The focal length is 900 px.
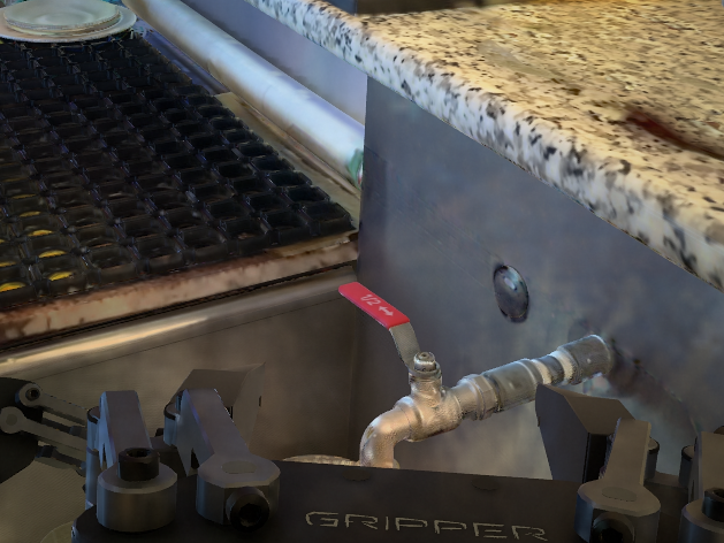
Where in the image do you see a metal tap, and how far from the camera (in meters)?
(471, 392), 0.511 meters

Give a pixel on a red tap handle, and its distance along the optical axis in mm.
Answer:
[404,346], 505 mm

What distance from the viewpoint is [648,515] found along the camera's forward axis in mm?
117

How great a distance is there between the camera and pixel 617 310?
1.787ft

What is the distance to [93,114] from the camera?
103.6cm

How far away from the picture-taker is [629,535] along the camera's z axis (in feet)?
0.375

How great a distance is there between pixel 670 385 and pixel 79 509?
53.9 centimetres

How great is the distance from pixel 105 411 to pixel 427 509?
0.173 ft

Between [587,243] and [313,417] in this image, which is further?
[313,417]

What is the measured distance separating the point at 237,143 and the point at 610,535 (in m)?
0.916

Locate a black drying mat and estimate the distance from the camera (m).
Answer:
[15, 163], 0.899 m

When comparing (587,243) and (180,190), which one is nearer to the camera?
(587,243)

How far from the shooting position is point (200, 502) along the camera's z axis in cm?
11.9

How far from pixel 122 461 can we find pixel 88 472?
0.049m

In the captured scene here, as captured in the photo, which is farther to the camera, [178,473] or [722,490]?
[178,473]

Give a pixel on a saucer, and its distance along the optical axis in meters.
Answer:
[79, 18], 1.309 meters

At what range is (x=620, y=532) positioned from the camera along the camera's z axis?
0.114m

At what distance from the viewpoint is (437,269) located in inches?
28.21

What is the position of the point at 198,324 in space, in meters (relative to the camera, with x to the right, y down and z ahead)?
(-0.141, 0.046, 0.778)

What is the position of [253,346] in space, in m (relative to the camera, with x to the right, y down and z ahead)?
(-0.098, 0.069, 0.820)

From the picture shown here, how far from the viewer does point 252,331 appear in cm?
81.1
